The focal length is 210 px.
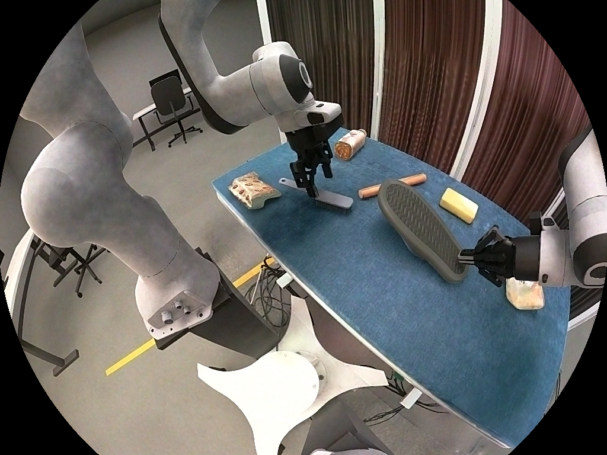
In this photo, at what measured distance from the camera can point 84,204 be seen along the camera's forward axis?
0.111 m

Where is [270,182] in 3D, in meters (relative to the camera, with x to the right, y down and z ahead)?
(-0.101, -0.139, 0.633)

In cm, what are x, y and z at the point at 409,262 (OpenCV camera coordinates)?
(22.9, 7.6, 41.0)

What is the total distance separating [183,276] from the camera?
31.5cm

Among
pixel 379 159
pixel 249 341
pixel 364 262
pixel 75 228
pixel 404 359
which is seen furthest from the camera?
pixel 379 159

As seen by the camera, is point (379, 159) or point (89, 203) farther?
point (379, 159)

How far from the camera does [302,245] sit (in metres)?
0.469

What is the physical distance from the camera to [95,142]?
12.8 centimetres

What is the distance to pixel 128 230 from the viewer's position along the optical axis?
0.200 m

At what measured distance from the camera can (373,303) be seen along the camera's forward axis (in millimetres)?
366

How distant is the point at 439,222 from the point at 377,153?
1.327 ft

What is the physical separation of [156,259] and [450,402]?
0.548 metres

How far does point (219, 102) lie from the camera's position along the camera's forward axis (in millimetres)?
259

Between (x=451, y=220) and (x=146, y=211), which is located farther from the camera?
(x=451, y=220)

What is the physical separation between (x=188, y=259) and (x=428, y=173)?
0.718 metres

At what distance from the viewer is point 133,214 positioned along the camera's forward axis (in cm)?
19.9

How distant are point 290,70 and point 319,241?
1.142ft
